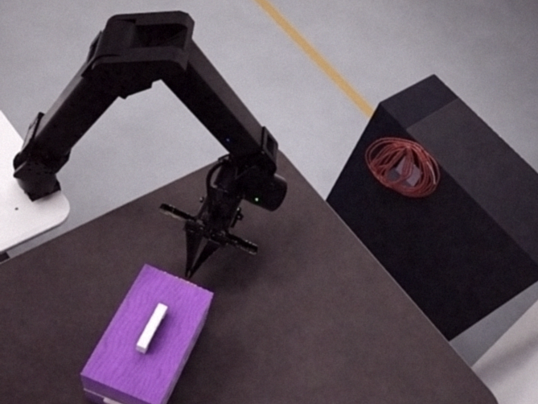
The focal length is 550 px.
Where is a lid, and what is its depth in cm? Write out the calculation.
Pixel: (149, 332)
Opposite edges: (110, 324), (184, 360)
Apparent size = √((184 - 110)² + (360 - 324)²) = 82 px
True size ≈ 11.1 cm
Distance = focal length · true size / apparent size = 550 · 11.1 / 82 = 74.5 cm
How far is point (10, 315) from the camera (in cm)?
83.8
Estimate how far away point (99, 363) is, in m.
0.712
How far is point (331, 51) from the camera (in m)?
2.506
